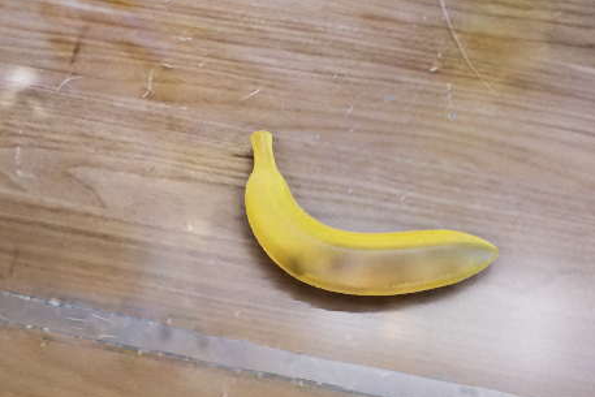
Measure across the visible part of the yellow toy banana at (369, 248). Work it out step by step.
Real size: about 14.2 cm
Endpoints: (246, 187), (444, 286)
Apparent size = sqrt((444 - 246)^2 + (286 - 187)^2) = 221 px
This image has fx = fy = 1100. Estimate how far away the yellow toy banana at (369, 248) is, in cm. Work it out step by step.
Depth = focal length * real size / apparent size = 1100 * 14.2 / 221 = 70.7 cm
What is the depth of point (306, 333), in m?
0.707
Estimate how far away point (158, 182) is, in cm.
74.3
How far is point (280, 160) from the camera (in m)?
0.747
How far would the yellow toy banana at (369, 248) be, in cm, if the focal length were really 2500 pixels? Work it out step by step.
Depth = focal length * real size / apparent size = 2500 * 14.2 / 221 = 160.6 cm
